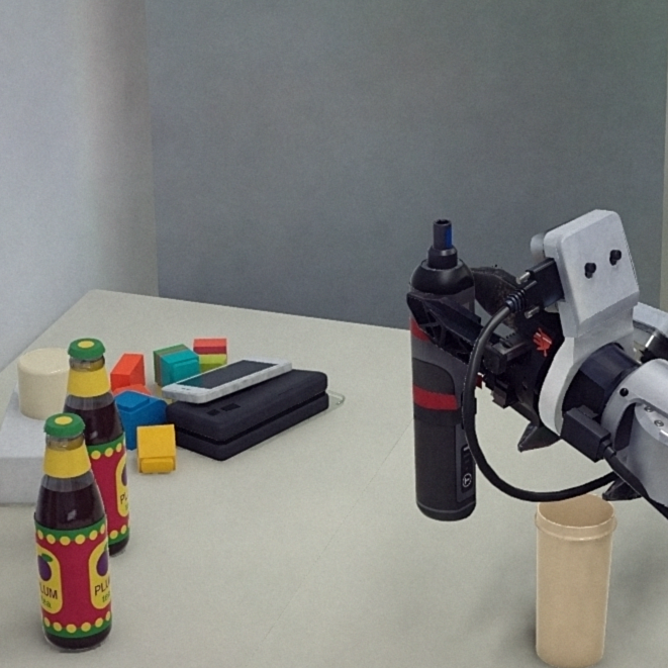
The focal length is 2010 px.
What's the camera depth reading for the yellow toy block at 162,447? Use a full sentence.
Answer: The camera is separated from the yellow toy block at 162,447 by 1.7 metres.
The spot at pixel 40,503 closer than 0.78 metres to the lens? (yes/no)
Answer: No
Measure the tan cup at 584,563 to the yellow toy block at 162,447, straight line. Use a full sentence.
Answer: The distance of the tan cup at 584,563 from the yellow toy block at 162,447 is about 0.5 metres.
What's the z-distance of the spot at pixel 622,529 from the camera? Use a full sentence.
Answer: Looking through the camera, the spot at pixel 622,529 is about 1.6 metres away.
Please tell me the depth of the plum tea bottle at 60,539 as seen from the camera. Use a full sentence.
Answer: The distance from the camera to the plum tea bottle at 60,539 is 1.4 metres.
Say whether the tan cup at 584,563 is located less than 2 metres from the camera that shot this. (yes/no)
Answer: Yes
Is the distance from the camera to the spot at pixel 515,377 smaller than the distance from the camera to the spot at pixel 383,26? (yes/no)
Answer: Yes
